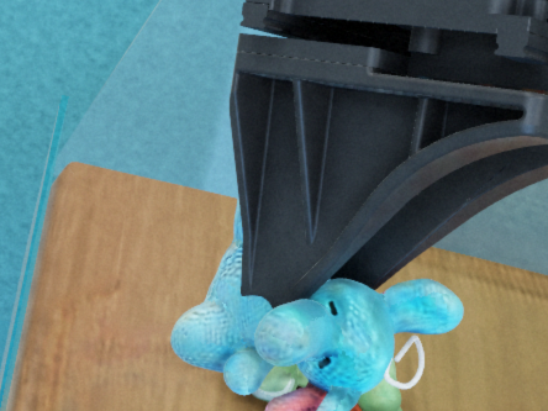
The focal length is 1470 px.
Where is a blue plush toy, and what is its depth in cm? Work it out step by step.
Pixel: (354, 361)
Opposite edges: (208, 289), (407, 388)
Size in pixels = √((407 - 208)² + (388 - 289)²) = 222 px
Real size ≈ 6.8 cm
Distance = focal length · real size / size in pixels = 1470 · 6.8 / 222 = 45.0 cm
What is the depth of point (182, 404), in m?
0.56
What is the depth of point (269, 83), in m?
0.43
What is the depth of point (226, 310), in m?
0.45
